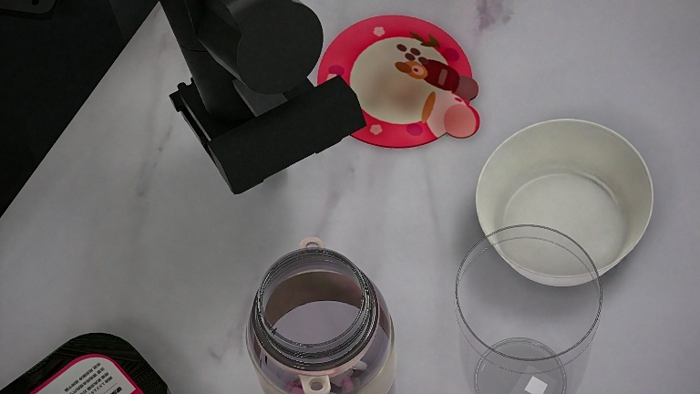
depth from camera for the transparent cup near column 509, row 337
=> 103.0 cm
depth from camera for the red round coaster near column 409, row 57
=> 113.5 cm
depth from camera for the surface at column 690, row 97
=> 110.7 cm
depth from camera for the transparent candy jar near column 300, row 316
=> 95.8 cm
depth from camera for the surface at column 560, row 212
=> 107.0 cm
